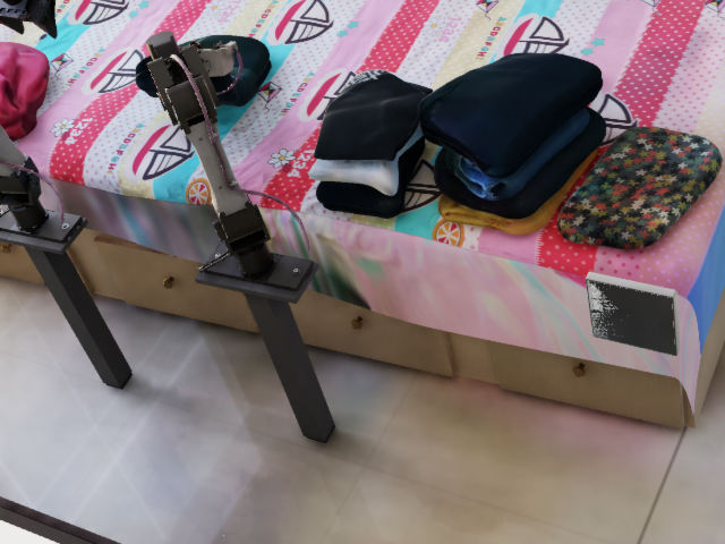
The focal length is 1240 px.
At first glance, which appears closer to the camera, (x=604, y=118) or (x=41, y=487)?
(x=604, y=118)

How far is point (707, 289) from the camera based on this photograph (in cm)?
227.5

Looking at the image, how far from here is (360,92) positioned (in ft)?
8.047

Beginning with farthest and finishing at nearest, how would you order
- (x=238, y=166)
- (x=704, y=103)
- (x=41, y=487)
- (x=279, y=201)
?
(x=41, y=487), (x=238, y=166), (x=704, y=103), (x=279, y=201)

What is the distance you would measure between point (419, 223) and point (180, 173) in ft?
1.889

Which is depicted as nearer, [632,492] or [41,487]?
[632,492]

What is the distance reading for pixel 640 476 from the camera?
249.7 cm

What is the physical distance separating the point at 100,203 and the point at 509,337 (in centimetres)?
98.7

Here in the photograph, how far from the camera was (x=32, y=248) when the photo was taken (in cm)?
264.8

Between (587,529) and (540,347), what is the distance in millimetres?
367

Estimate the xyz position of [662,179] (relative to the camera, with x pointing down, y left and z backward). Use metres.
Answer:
(-0.169, -0.547, -2.273)

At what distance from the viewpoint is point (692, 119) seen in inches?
95.55

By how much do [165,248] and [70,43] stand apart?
662mm

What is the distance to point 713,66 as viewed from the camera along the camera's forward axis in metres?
2.522

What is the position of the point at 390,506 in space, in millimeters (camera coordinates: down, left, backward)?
(485, -58, -2579)

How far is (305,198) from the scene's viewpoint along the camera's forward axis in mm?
2517

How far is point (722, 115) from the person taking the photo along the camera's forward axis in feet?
7.930
